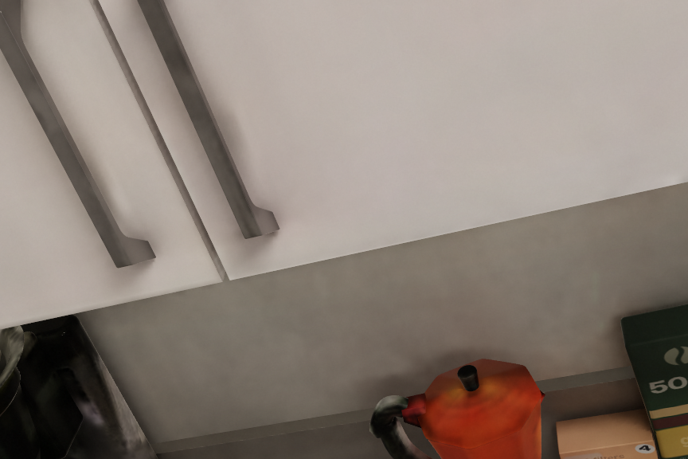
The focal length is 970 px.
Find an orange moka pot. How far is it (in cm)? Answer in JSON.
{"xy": [494, 394], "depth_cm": 82.8}
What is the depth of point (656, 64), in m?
0.485
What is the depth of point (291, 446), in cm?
108.9
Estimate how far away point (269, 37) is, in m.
0.507
